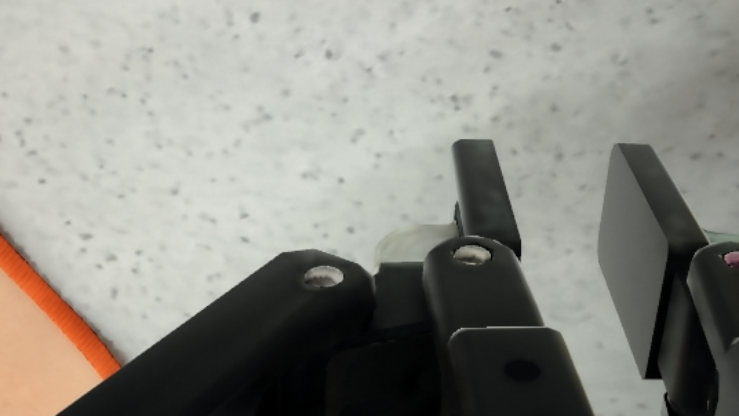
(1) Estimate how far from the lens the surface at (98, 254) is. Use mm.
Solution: 258 millimeters.
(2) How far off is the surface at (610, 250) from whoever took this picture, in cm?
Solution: 17 centimeters.
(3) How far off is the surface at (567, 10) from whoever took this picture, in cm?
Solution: 23 centimeters.
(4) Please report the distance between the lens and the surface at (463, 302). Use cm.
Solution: 12 centimeters.
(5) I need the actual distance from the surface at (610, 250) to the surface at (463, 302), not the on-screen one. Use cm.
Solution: 6 centimeters.
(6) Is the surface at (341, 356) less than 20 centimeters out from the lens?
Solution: Yes.
